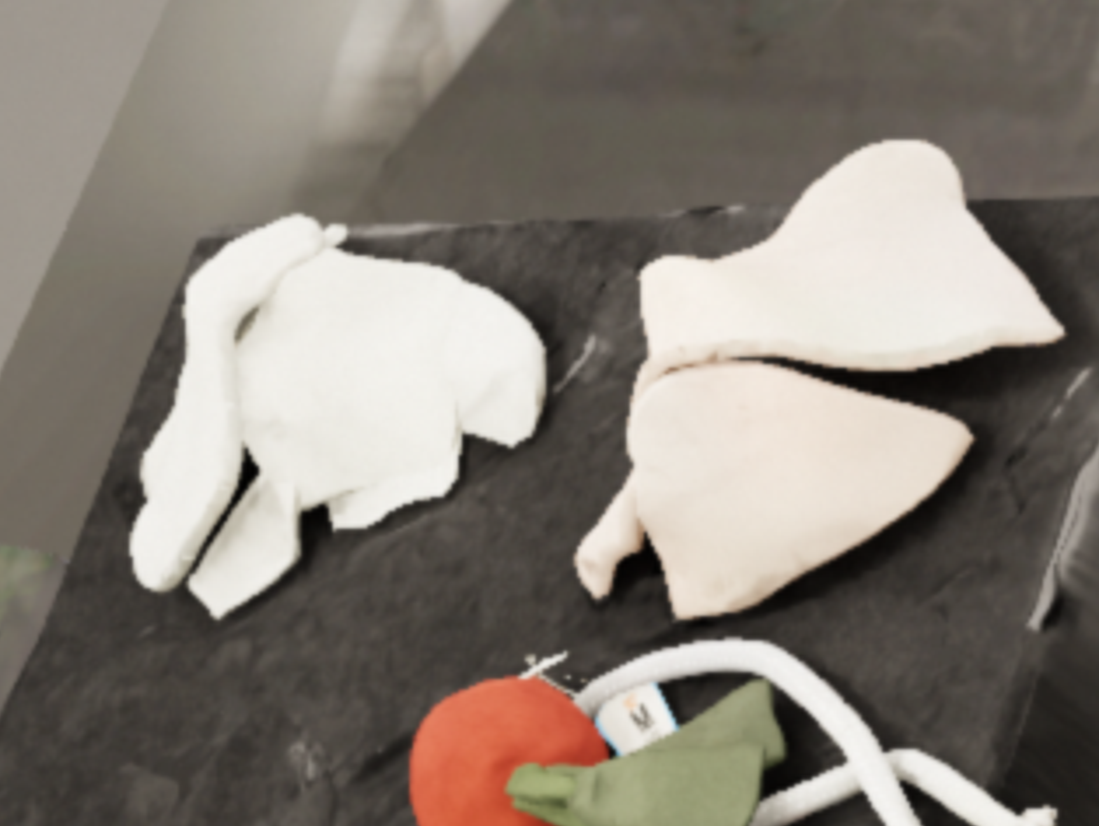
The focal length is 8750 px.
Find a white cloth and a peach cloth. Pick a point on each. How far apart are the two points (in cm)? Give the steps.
White cloth: at (355, 344), depth ≈ 387.2 cm
Peach cloth: at (768, 446), depth ≈ 361.9 cm
Gap in the image plane ≈ 17.1 cm
Depth gap = 387.2 − 361.9 = 25.3 cm
Total distance = √(gap in the image plane² + depth gap²) = √(17.1² + 25.3²) = 30.5 cm
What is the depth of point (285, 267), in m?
3.885
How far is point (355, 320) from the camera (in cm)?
387.7
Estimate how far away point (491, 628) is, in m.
3.775
